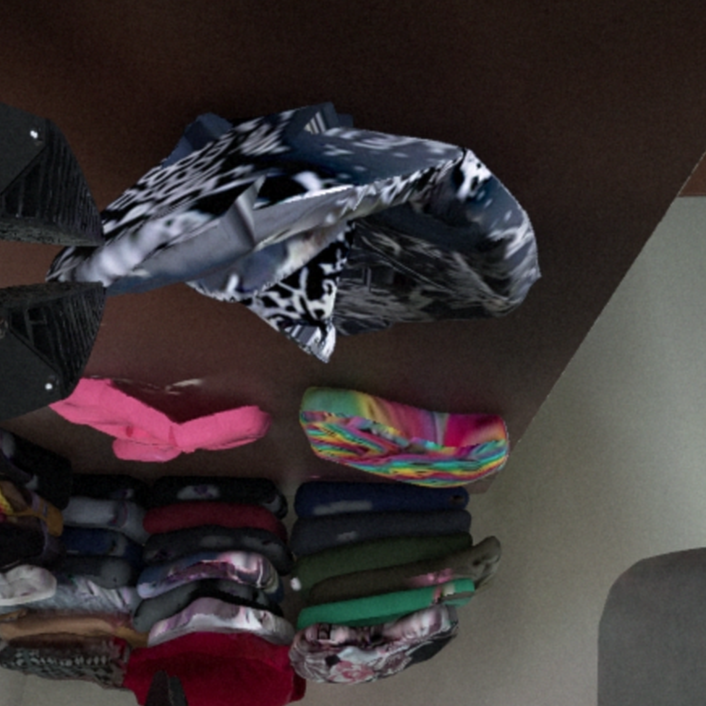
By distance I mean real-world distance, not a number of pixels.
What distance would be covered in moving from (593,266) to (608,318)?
3.448 ft

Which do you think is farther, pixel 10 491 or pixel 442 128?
pixel 10 491

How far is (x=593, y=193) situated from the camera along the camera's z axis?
31.9 centimetres

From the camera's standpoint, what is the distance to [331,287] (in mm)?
305

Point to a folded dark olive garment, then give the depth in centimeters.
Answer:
[407, 575], 96.1 centimeters

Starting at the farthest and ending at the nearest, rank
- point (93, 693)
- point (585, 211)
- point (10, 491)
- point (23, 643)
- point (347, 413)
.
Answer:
point (93, 693) > point (23, 643) > point (10, 491) > point (347, 413) > point (585, 211)

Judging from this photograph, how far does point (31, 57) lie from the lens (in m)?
0.238

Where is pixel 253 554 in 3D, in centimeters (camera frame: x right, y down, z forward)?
(-16.1, 32.1, 98.4)

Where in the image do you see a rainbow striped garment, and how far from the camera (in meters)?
(391, 441), 0.621 meters

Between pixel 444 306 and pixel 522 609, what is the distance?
0.952 m

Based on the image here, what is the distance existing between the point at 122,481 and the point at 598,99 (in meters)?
0.979

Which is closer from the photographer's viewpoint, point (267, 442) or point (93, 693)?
point (267, 442)

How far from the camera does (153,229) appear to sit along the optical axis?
0.186 metres

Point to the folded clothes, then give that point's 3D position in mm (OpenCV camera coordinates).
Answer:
(246, 531), at (-174, 289, 996)

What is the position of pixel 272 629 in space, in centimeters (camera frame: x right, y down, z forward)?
(-12.4, 42.0, 94.8)

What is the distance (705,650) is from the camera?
0.211 metres

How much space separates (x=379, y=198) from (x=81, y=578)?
3.235 ft

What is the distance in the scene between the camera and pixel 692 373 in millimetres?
1305

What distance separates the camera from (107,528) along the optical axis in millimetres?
1016

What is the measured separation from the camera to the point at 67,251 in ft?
0.724
